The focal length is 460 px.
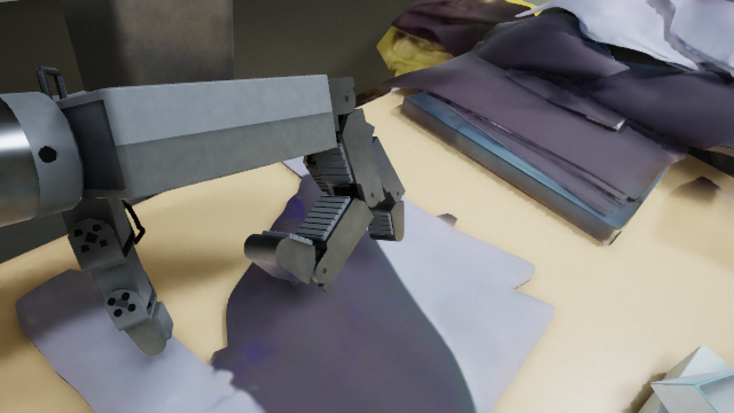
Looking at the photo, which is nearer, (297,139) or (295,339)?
(297,139)

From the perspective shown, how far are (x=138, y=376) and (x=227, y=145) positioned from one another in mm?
210

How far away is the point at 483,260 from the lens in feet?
1.389

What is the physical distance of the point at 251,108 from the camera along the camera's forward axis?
6.85 inches

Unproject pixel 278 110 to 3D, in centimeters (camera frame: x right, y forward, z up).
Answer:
(-3.6, 18.5, 3.9)

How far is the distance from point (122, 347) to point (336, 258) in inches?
7.26

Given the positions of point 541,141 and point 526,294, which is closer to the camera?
point 526,294

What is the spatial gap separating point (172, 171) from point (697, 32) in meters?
0.775

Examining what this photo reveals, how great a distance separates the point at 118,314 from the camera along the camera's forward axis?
24.2cm

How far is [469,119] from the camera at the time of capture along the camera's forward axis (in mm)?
582

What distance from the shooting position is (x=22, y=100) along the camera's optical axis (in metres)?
0.146

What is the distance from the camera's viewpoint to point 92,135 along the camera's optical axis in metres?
0.144

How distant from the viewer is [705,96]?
0.586m

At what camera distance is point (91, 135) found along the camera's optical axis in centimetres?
14.4

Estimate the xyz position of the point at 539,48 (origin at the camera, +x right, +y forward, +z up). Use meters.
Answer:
(0.260, 0.688, 0.237)

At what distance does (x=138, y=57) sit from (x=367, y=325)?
359 mm

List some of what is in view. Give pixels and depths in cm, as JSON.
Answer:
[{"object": "dark blue rectangular slab", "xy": [466, 133], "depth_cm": 55.8}]

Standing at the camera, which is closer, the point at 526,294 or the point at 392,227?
the point at 392,227
